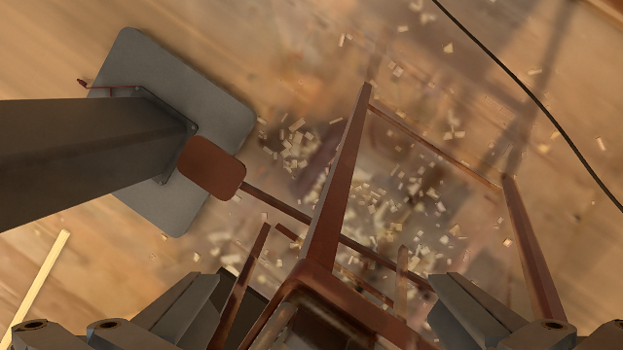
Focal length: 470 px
Which one's nearer, the spot at pixel (360, 281) or the spot at pixel (291, 273)?
=> spot at pixel (291, 273)
Quick one: depth of the spot at pixel (311, 329), in inches? Just the number.
=> 9.6
Please give distance of the spot at pixel (235, 147) from the spot at pixel (360, 281). Measure in inches. Just the number.
=> 18.8
The spot at pixel (256, 116) or the spot at pixel (348, 314), farther from camera?
=> spot at pixel (256, 116)
Say the depth of the spot at pixel (235, 147). Measure in inches. Just the number.
=> 47.6
How far is the spot at pixel (159, 323) from me, looking through this camera, in inches? Just the number.
=> 5.2
